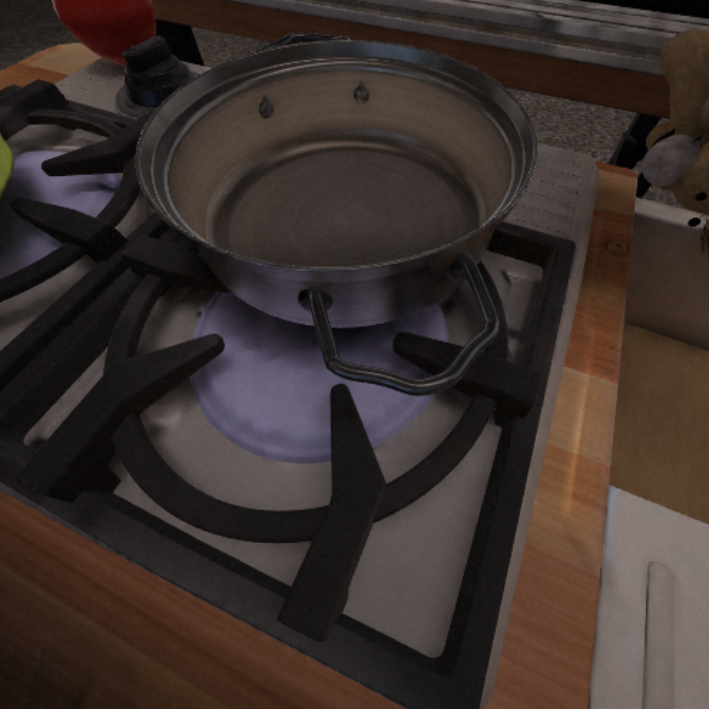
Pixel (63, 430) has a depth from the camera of 9cm.
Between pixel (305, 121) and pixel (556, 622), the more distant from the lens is pixel (305, 121).
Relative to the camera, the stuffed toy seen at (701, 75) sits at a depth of 10cm.
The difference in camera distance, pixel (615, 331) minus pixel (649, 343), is -10cm.
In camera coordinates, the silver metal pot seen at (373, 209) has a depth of 12cm.
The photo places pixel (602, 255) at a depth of 14cm.
